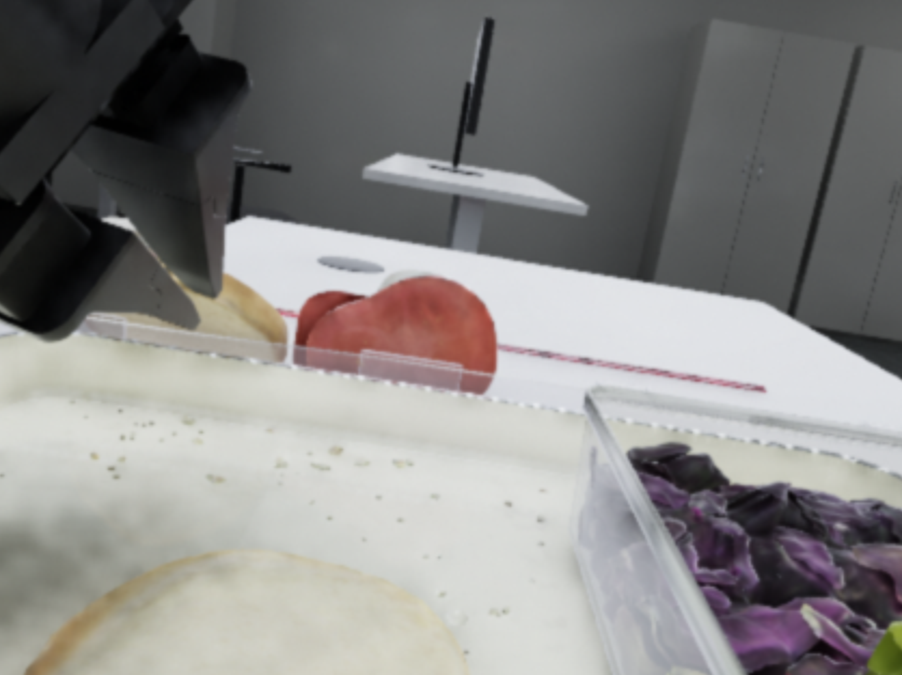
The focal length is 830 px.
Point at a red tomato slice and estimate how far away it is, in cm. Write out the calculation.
Pixel: (443, 320)
Opposite edges: (337, 306), (495, 329)
Size in the image = sqrt((495 - 337)^2 + (329 - 306)^2) = 160 px
Physical size: about 6.9 cm
Distance = focal length * physical size / size in the image = 830 * 6.9 / 160 = 35.8 cm
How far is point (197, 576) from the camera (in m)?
0.203
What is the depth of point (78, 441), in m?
0.293
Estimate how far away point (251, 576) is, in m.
0.207
